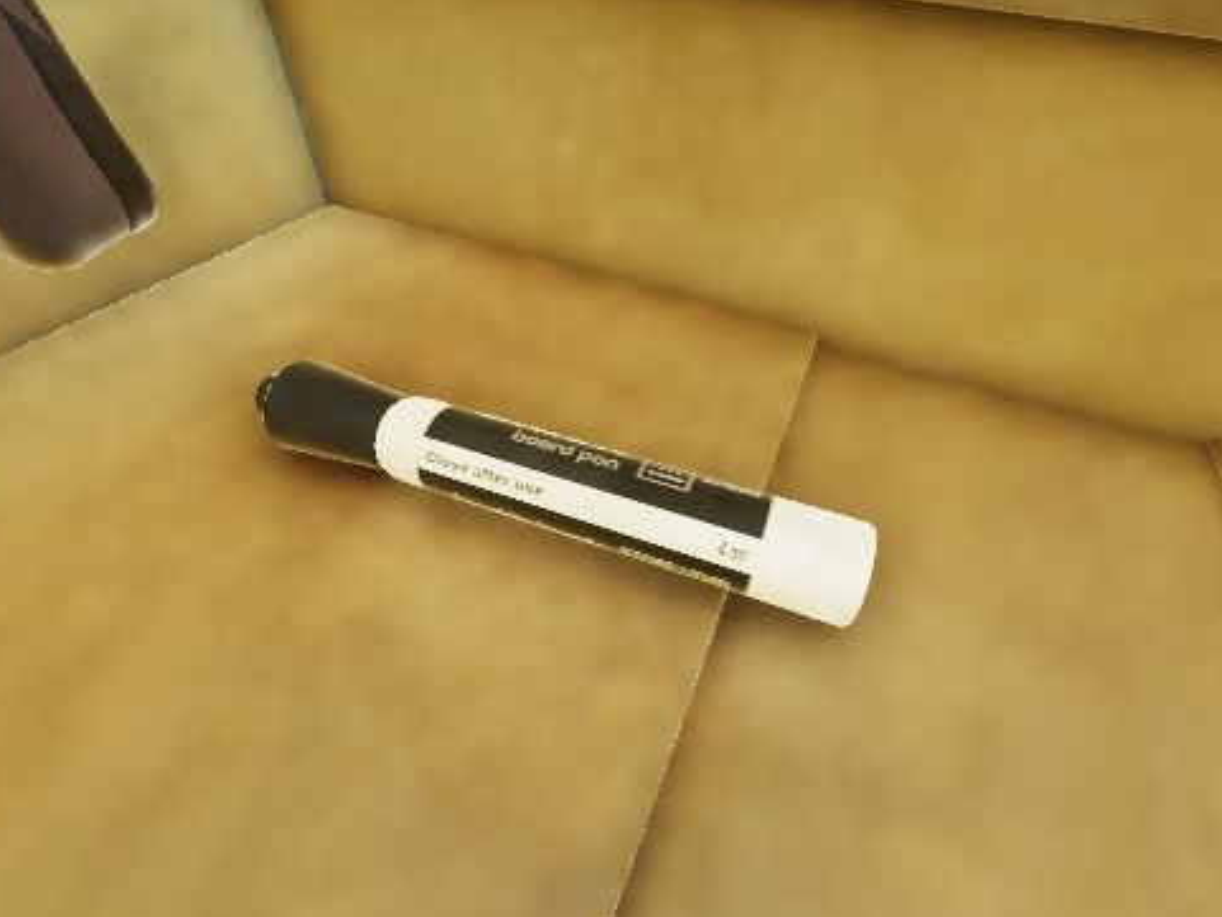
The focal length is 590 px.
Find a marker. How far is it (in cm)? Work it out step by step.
Position in the image: (781, 544)
Edge pixels: (384, 418), (868, 579)
Span in the image = √((868 - 384)² + (579 - 418)²) = 510 px
Real span ≈ 9.0 cm
Depth = focal length · real span / span in the image = 590 · 9.0 / 510 = 10.4 cm
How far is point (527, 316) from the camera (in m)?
0.17
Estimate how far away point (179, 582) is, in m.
0.10
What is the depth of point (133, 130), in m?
0.15
